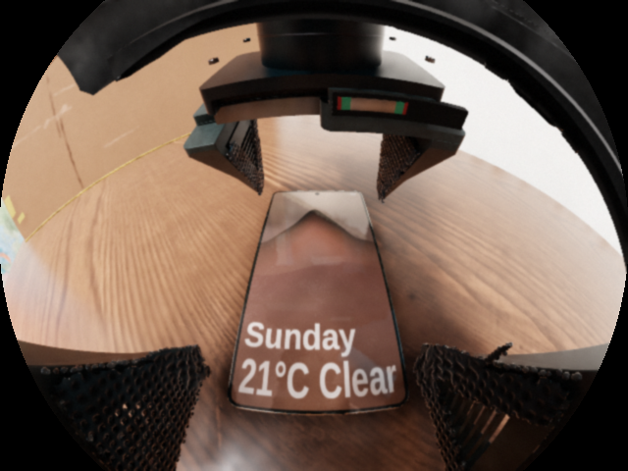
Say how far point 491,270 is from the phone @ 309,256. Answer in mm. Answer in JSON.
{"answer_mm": 138}
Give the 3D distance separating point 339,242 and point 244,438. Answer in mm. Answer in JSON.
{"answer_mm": 121}
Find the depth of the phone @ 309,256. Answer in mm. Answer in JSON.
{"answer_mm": 129}
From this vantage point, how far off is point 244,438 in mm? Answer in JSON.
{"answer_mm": 60}
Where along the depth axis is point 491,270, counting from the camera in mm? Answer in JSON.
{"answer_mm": 125}
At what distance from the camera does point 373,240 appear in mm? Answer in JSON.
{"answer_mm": 138}
